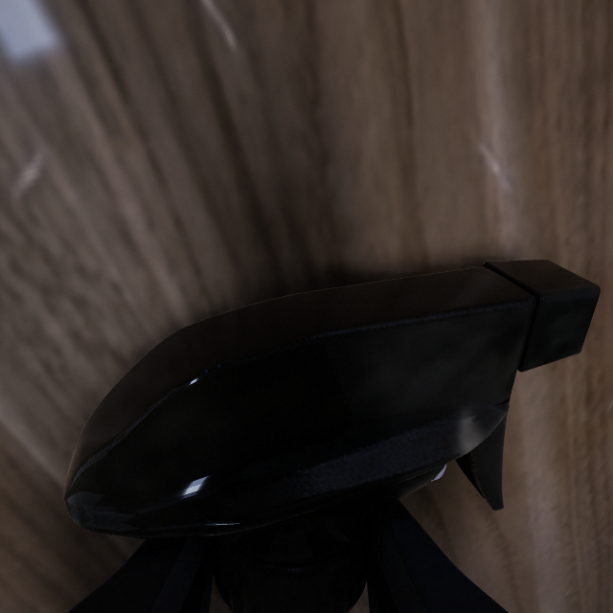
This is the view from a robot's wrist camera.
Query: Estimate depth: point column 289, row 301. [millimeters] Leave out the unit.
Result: 79
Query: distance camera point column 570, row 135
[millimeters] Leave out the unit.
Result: 101
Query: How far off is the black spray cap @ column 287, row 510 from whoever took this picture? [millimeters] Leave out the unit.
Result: 72
